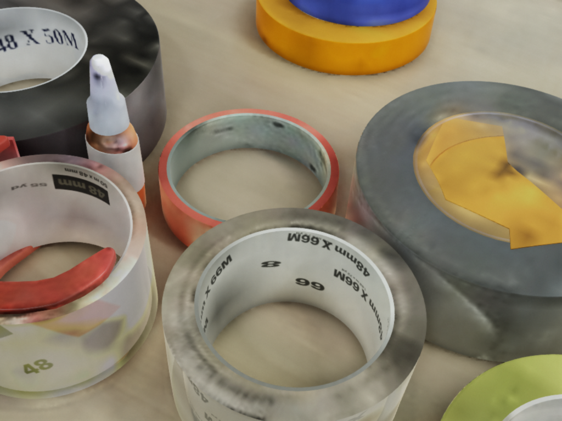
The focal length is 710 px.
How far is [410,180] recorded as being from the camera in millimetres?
308

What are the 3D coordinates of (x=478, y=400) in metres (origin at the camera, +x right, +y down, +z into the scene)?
(0.065, 0.063, 0.234)

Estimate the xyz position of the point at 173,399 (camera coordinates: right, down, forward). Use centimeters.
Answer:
(-4.3, 7.6, 28.5)

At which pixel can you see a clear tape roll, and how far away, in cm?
[214, 263], 27.2 cm

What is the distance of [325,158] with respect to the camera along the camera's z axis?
13.94 inches

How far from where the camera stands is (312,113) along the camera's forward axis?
41.3 centimetres

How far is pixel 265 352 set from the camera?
30.1 cm

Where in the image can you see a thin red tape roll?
(222, 138)

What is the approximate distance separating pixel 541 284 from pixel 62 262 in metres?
0.211

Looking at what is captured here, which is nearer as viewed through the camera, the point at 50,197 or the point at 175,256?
the point at 50,197

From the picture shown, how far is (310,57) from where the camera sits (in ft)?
1.430

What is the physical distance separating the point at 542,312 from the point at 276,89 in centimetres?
21.7

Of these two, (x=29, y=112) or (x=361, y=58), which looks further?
(x=361, y=58)

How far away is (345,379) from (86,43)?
9.11 inches

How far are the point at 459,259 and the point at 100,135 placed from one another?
0.164 m

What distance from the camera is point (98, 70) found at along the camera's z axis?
29.4 cm

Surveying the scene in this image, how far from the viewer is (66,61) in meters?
0.414

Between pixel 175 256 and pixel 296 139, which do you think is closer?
pixel 175 256

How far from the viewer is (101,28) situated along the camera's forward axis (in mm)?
381

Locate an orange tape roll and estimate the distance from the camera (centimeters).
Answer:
(392,51), 43.4 centimeters
